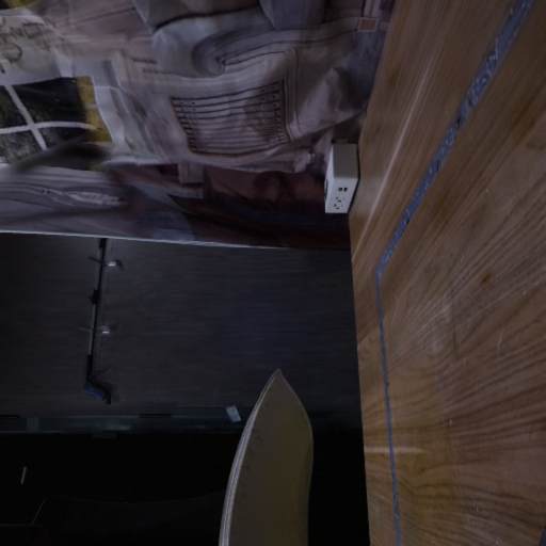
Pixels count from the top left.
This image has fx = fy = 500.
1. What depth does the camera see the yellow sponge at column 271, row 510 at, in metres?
The depth is 0.142 m.
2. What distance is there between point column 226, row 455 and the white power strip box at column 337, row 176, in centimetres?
Approximately 147.2 cm.
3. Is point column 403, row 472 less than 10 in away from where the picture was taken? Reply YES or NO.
NO
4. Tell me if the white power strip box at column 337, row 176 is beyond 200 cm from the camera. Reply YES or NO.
NO
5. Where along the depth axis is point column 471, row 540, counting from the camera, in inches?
The camera is 15.4 in from point column 471, row 540.
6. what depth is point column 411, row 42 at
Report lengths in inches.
Looks like 21.6 in.
